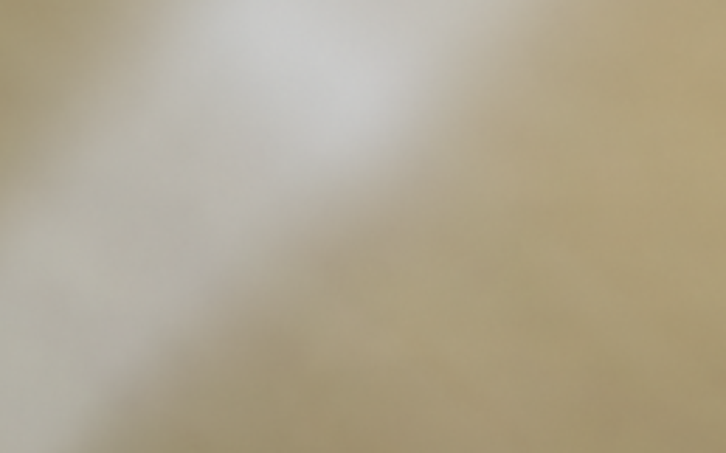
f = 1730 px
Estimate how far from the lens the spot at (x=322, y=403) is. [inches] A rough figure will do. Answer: 3in.
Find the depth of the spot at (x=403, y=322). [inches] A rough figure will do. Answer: 3in.
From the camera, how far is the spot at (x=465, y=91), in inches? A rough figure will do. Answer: 3in.
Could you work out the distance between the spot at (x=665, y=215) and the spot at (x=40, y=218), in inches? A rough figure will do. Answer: 1in.
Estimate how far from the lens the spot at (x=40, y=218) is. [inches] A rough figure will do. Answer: 3in.
